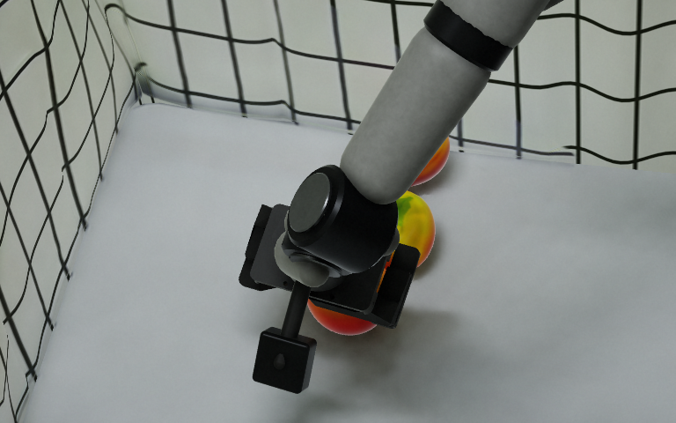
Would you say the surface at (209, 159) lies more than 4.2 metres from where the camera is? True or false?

False.

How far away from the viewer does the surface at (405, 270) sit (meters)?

1.82

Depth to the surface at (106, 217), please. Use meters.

2.03

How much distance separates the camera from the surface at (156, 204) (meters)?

2.03

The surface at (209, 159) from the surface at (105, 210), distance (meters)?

0.10

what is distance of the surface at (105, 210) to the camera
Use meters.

2.03

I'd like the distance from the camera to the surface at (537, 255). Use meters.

1.96

